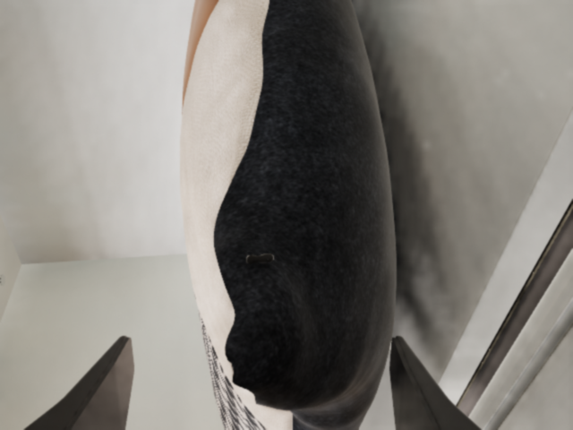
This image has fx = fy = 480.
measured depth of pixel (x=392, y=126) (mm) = 291
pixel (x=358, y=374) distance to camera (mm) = 165
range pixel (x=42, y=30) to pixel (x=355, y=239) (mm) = 539
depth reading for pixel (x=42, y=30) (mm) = 550
